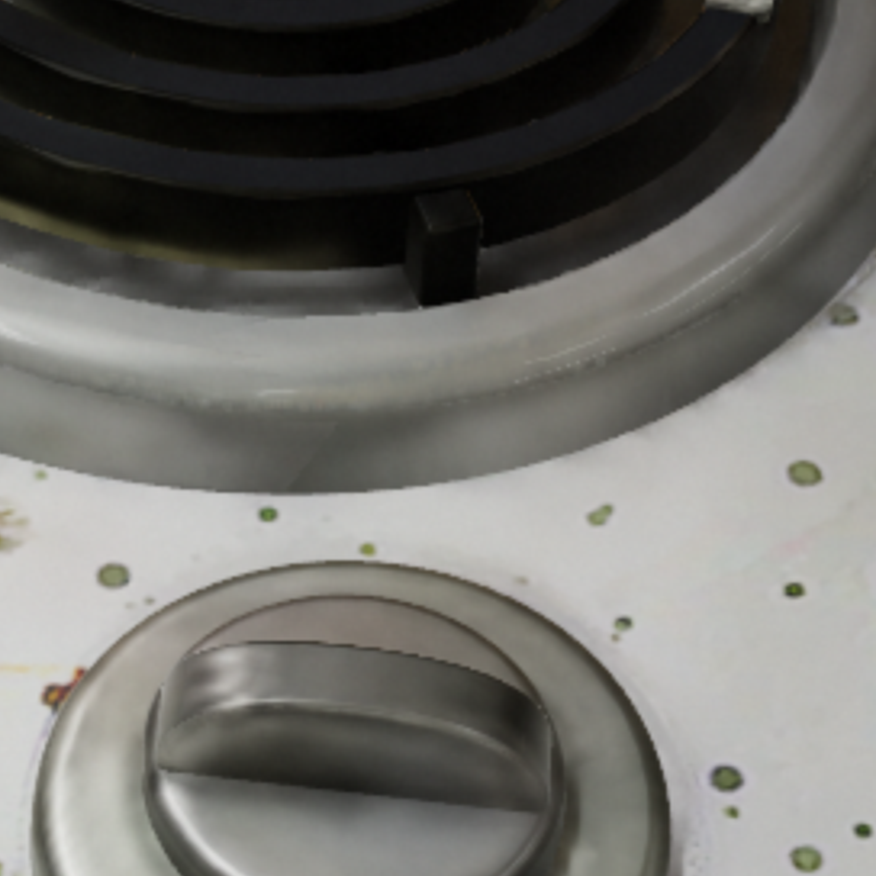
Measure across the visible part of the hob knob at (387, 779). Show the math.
Actual span ≈ 3.4 cm
Edge pixels: (142, 779), (562, 779)
Span in pixels = 562 − 142 = 420 px
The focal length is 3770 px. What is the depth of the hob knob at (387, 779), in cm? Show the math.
Depth = focal length × actual span ÷ span in pixels = 3770 × 3.4 ÷ 420 = 30.5 cm
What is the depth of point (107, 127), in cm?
34.7
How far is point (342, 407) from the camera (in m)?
0.336
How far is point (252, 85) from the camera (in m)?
0.345
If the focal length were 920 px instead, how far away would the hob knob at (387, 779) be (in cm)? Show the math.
Depth = focal length × actual span ÷ span in pixels = 920 × 3.4 ÷ 420 = 7.4 cm
